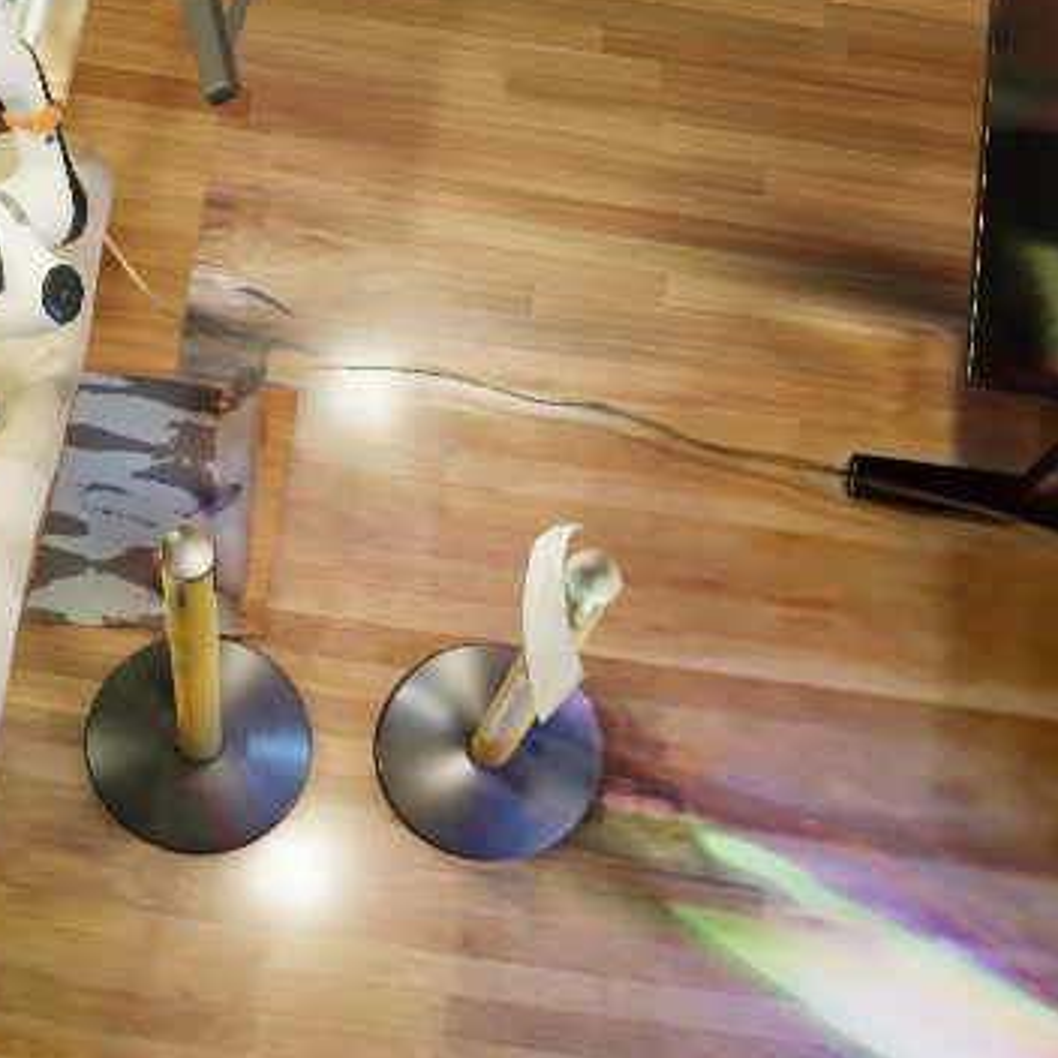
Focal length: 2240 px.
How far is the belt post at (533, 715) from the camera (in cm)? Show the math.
Actual size ≈ 30.9 cm
Endpoints: (460, 644), (598, 779)
Size in the image = √((598 - 460)² + (779 - 644)²) = 193 px
Depth = focal length · actual size / size in the image = 2240 · 30.9 / 193 = 358.6 cm
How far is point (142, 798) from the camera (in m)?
3.520
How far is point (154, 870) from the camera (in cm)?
352.3
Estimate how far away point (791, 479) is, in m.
3.747
